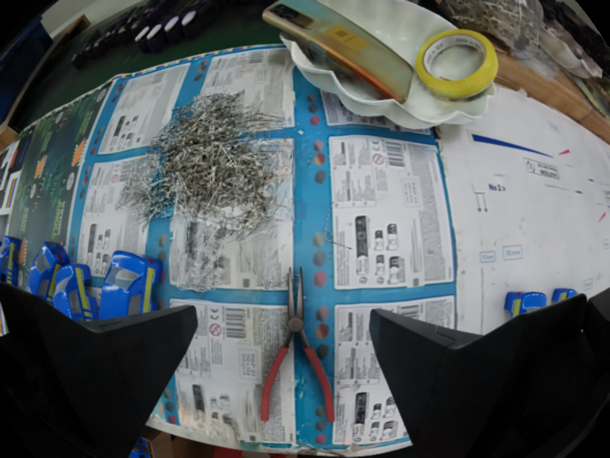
Is point 127,47 further back in the scene than the yellow tape roll at 463,91?

Yes.

Checking: how far is the yellow tape roll at 463,91 from the red handled pliers at 297,323? Tell me briefly.

Estimated: 0.268 m.

Based on this photo, what's the distance between point 491,182 and the smartphone at 318,24? Answer in a sentence.

My estimate is 0.233 m.

What is the distance between the camera and the red handled pliers at 297,323? Tell me briefly.

Approximately 0.171 m.

Tell me if the smartphone at 318,24 is beyond 0.072 m from the camera.

Yes.

how far away is point 395,138 from the camera in this shot
Answer in a sentence.

Point 395,138 sits about 0.211 m away.

